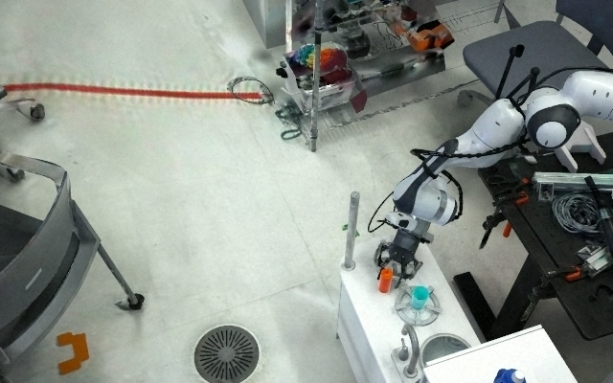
Range to the faucet at (x=410, y=371) (m)? Number only.
Answer:
1.83
Which one is less deep in the scene, pixel (x=358, y=379) or pixel (x=575, y=304)?
Answer:
pixel (x=575, y=304)
Compare the depth of pixel (x=590, y=211) and pixel (x=509, y=33); which is closer to the camera?
Answer:
pixel (x=590, y=211)
Please tell me the depth of the coiled grey cable at (x=598, y=228) as seen from the camera. Report lengths in m. Number only.
Answer:
1.84
